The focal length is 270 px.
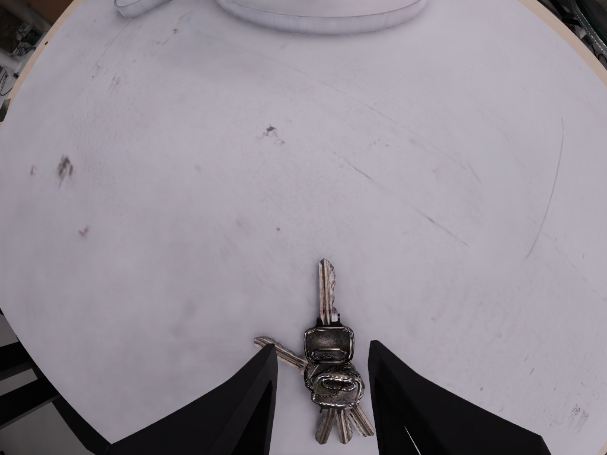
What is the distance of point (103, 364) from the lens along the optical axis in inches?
5.18

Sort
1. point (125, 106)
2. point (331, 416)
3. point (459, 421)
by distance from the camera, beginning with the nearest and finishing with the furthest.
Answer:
point (459, 421)
point (331, 416)
point (125, 106)

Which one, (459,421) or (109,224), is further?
(109,224)

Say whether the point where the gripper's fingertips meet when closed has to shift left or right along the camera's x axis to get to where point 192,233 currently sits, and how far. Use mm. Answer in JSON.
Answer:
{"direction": "left", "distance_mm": 65}

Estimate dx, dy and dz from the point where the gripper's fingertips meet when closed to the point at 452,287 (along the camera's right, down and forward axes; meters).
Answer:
(0.069, -0.019, 0.024)

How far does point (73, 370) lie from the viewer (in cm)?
13.3

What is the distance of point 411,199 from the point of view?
128 mm

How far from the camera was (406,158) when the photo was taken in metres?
0.130

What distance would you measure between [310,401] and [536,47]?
0.301 m

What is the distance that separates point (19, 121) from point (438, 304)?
1.227ft

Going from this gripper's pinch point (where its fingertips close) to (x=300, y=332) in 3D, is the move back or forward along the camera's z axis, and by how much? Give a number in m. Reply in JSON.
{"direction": "forward", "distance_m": 0.027}

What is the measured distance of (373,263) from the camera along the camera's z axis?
128 mm

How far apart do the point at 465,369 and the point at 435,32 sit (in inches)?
8.17

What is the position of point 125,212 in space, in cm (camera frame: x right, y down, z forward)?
(-10.3, -0.8, 13.5)

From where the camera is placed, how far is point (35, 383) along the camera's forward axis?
0.310 m

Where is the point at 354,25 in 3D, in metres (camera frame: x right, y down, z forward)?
(0.030, -0.117, 0.127)

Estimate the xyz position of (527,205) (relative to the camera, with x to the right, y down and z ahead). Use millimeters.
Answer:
(133, -13, 125)

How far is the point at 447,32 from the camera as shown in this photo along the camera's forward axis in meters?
0.132

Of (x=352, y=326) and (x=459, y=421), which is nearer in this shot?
(x=459, y=421)

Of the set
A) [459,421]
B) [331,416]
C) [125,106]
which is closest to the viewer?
[459,421]

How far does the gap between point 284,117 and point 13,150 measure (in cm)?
26.6

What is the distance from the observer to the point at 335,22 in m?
0.124

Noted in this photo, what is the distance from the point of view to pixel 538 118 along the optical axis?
0.415ft

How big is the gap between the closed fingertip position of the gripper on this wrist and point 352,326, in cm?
3.1

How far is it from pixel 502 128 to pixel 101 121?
257 millimetres

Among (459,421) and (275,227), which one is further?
(275,227)
